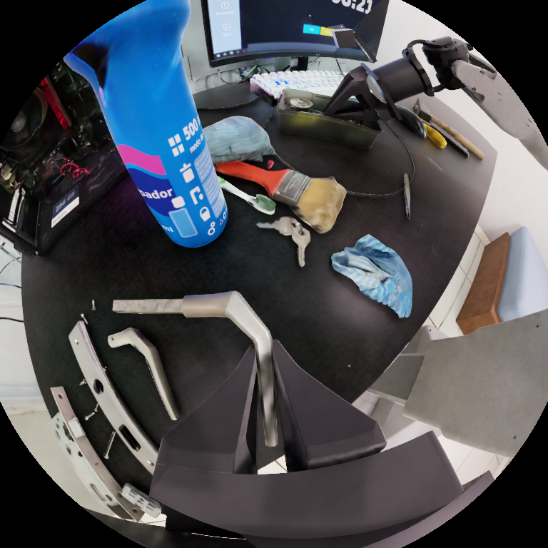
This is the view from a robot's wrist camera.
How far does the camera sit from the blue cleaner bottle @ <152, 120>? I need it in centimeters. It's 7.4cm away.
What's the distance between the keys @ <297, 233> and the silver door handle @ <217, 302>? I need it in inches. Roughly 4.7in in a straight line.
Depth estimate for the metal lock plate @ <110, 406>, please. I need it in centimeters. The camera is 12.9cm from the metal lock plate @ <110, 406>.
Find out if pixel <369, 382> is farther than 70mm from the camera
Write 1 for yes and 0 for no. 1
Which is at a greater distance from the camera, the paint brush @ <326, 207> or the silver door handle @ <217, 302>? That's the paint brush.
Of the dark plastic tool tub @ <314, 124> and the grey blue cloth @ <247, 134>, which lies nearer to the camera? The grey blue cloth is nearer.
